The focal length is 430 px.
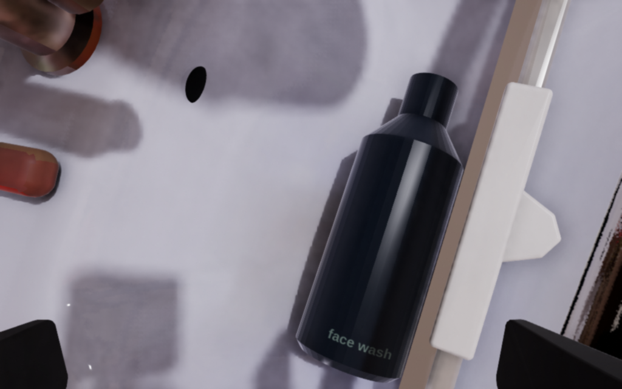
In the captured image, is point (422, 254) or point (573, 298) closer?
point (573, 298)

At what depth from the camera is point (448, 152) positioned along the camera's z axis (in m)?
0.222

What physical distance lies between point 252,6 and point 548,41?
15.0cm

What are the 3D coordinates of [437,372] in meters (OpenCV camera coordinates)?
(0.064, 0.090, 0.218)

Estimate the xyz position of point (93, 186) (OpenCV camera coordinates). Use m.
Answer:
(-0.102, -0.004, 0.201)

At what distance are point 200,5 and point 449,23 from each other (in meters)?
0.155

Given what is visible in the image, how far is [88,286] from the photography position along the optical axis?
207 mm

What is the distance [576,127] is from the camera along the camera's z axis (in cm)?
23.8

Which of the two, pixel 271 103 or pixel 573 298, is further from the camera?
pixel 271 103

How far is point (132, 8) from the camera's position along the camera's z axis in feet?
0.657

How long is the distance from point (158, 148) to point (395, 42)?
0.161m

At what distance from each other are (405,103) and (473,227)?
7.8 centimetres

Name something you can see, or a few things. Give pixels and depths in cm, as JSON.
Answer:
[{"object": "small reddish-brown block", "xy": [35, 175], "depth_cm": 18.8}, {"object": "dark blue bottle", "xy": [415, 210], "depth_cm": 21.5}]

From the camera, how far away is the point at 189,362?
22.3 centimetres

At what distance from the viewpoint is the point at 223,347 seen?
0.237m

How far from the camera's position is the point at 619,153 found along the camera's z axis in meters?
0.219

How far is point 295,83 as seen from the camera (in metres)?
0.252

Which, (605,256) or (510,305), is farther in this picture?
(510,305)
